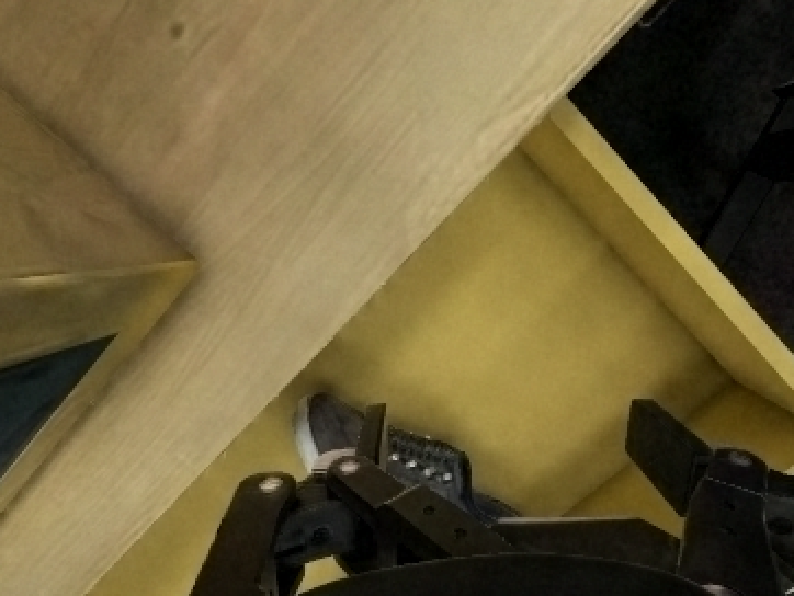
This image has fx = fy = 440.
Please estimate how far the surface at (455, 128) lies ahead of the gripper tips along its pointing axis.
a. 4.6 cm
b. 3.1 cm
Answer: a
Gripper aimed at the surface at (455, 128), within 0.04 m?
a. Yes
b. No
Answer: b
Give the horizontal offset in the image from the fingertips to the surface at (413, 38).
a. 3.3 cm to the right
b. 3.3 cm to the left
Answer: b
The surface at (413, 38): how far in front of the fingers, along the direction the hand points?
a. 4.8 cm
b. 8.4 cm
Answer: a
